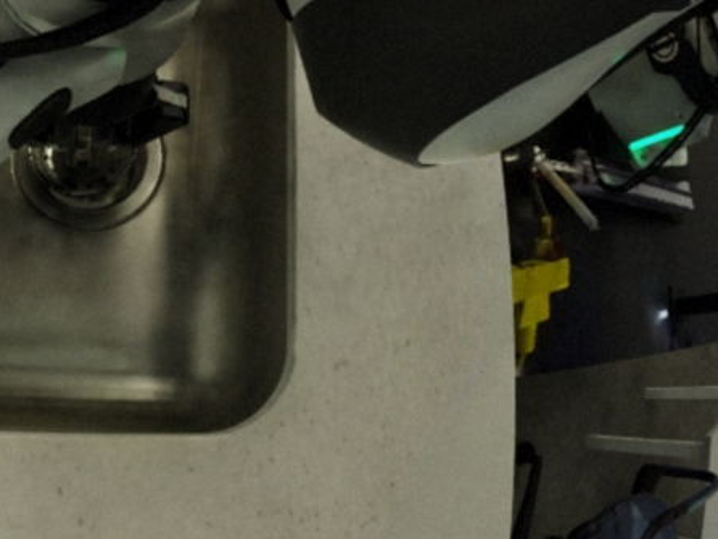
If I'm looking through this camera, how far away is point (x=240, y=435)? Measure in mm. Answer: 244
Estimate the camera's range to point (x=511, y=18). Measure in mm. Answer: 120
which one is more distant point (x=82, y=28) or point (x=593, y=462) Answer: point (x=593, y=462)
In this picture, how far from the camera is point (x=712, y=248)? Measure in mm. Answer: 817
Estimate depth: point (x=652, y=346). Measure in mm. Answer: 667
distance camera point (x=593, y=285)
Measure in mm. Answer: 614
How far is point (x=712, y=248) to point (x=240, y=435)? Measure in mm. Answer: 887
